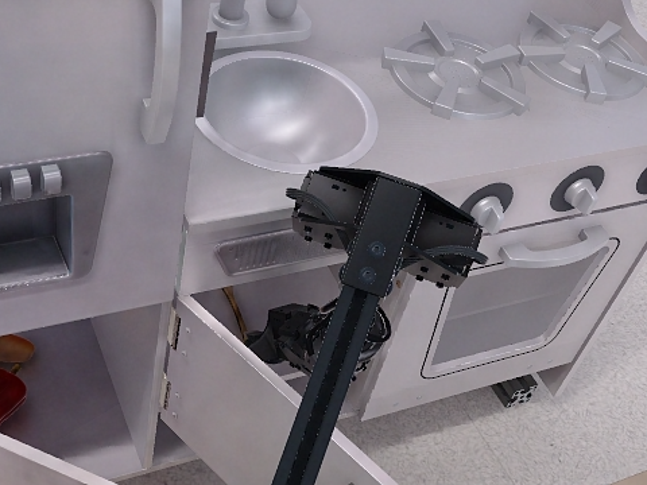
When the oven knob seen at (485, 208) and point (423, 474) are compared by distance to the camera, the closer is the oven knob seen at (485, 208).
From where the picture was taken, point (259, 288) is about 1016 mm away.
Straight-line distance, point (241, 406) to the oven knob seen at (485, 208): 271 mm.
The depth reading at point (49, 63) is 553 mm.
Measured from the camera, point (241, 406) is 779 mm away.
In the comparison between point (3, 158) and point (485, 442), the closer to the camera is point (3, 158).
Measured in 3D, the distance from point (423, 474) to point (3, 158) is 738 mm.
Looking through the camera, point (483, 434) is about 1223 mm away.
